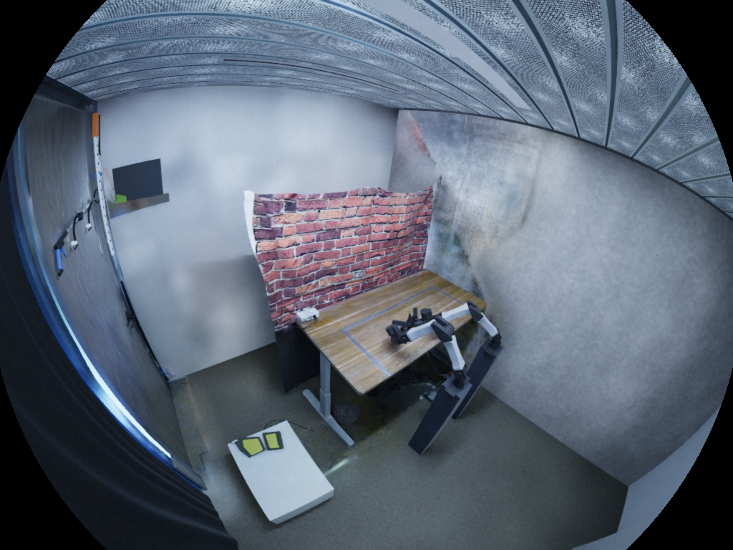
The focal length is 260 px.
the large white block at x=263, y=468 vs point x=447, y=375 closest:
large white block at x=263, y=468
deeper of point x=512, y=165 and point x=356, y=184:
point x=356, y=184
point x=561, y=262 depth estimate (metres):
1.6
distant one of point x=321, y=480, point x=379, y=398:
point x=379, y=398
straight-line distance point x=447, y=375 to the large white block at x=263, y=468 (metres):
1.9
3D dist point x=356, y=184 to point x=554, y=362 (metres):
2.5
